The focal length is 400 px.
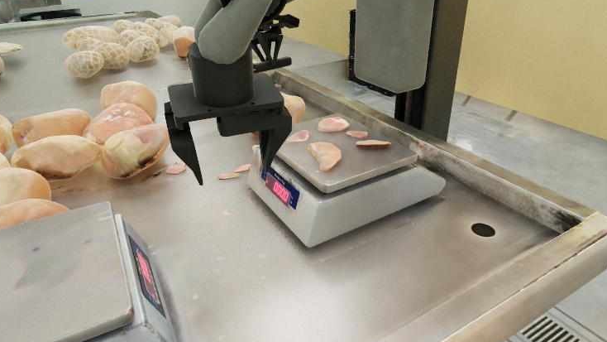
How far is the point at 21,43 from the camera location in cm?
211.0

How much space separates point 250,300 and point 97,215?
0.223 meters

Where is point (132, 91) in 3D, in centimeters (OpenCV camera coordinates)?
(-42.7, -19.9, 101.3)

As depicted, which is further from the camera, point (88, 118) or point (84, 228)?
point (88, 118)

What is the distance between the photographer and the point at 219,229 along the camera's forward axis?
66.2cm

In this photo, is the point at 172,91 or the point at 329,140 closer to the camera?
the point at 172,91

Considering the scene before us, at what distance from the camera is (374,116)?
3.137 ft

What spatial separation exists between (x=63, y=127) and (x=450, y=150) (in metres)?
0.798

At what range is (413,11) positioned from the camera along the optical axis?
2.635 ft

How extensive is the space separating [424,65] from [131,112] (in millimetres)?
672

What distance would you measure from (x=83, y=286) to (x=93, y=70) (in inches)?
47.99

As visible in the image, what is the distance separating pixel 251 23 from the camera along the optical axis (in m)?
0.321

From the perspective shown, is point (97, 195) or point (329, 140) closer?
point (329, 140)

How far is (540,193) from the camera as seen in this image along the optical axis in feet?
2.122

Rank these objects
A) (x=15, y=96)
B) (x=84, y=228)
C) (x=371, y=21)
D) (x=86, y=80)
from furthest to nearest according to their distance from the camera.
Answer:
(x=86, y=80) > (x=15, y=96) > (x=371, y=21) > (x=84, y=228)

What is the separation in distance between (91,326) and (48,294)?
7.3 centimetres

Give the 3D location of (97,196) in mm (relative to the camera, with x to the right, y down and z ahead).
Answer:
(-389, 48, 765)

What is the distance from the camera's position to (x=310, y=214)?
1.921 ft

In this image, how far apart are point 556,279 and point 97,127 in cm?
88.0

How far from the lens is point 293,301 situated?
52.5 cm

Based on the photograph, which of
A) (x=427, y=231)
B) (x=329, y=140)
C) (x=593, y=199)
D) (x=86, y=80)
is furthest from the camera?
(x=593, y=199)

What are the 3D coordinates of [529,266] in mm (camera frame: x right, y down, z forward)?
(283, 119, 505)

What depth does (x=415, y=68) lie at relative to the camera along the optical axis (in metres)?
0.869
